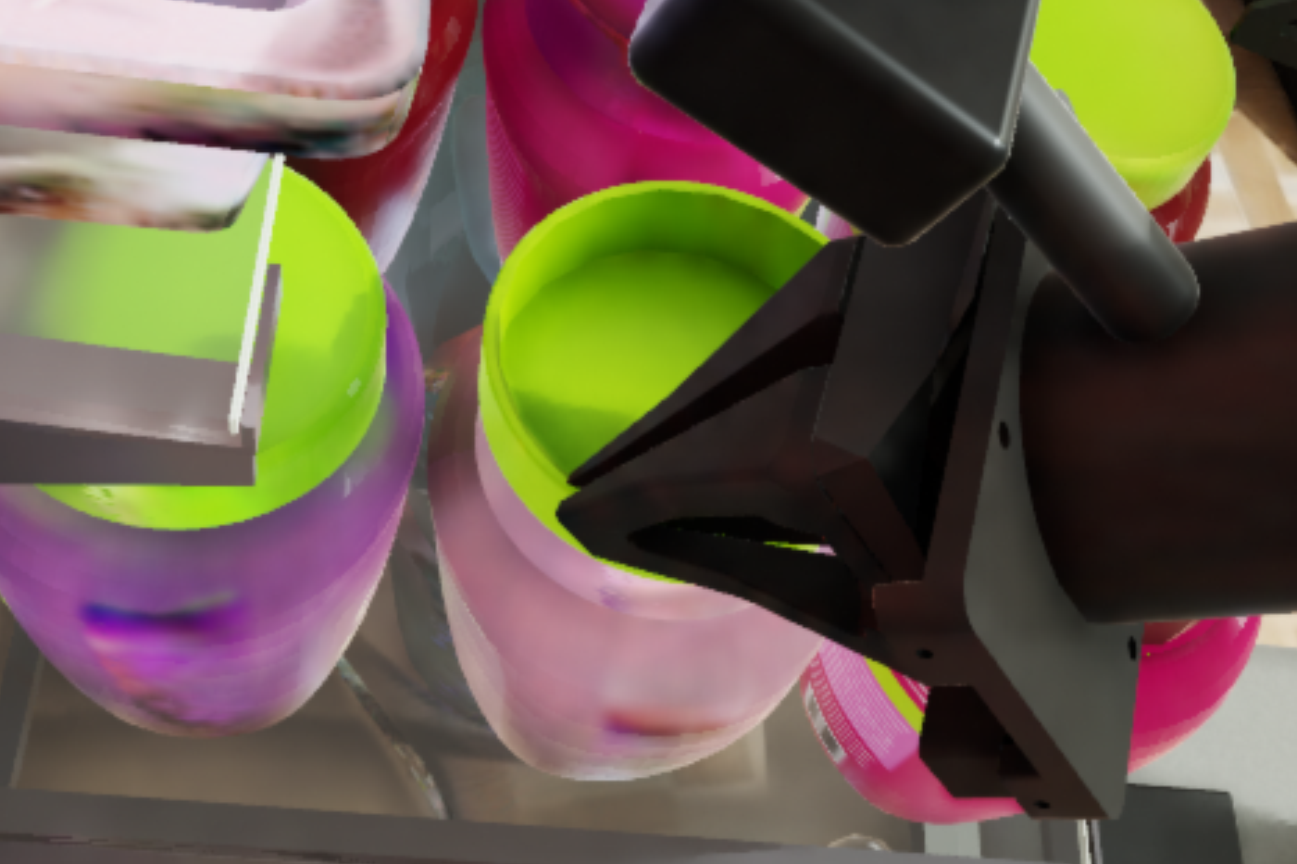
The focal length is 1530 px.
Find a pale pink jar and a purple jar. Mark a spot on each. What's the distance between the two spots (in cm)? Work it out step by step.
Pale pink jar: pixel (634, 707), depth ≈ 34.9 cm
Purple jar: pixel (254, 601), depth ≈ 33.3 cm
Gap across the image ≈ 8.5 cm
Depth gap = 34.9 - 33.3 = 1.6 cm
Distance = sqrt(gap across the image^2 + depth gap^2) = sqrt(8.5^2 + 1.6^2) = 8.6 cm
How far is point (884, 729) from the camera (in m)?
0.41
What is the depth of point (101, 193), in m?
0.23
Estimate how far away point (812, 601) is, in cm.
27.3
